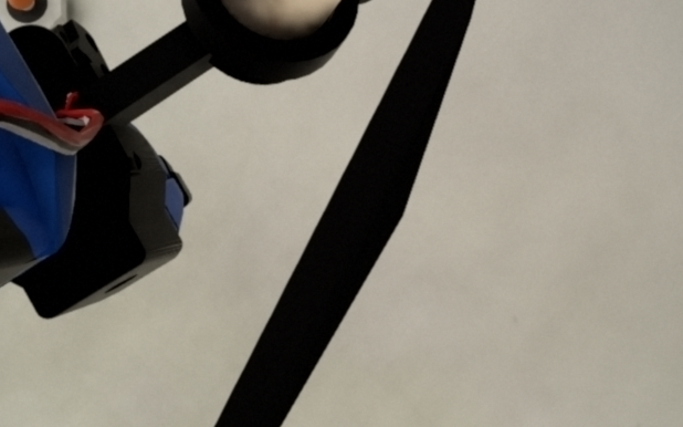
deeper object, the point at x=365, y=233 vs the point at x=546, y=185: the point at x=546, y=185
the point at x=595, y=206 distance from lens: 38.2 cm
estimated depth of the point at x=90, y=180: 20.6 cm
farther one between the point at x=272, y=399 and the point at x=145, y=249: the point at x=145, y=249
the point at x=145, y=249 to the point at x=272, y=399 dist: 7.1 cm
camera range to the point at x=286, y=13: 18.8 cm
